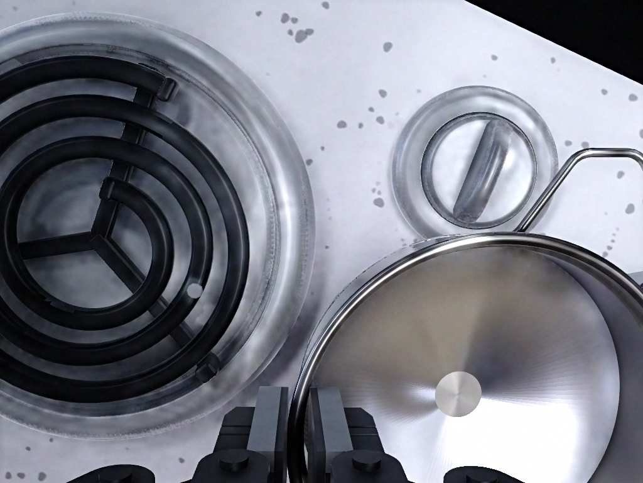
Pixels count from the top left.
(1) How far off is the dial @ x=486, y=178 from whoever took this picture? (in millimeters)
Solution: It's 193 mm away.
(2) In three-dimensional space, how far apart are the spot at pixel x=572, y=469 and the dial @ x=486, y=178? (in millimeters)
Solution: About 85 mm, straight-line.
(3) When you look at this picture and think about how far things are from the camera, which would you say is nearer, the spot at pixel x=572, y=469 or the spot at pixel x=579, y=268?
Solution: The spot at pixel x=579, y=268, I think.
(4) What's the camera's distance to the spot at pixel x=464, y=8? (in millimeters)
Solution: About 208 mm.
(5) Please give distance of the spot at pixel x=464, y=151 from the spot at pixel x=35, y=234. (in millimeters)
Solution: Around 136 mm, point to point.
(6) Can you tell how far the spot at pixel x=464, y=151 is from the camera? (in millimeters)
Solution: It's roughly 202 mm from the lens.
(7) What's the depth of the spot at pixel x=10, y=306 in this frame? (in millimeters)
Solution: 208 mm from the camera.
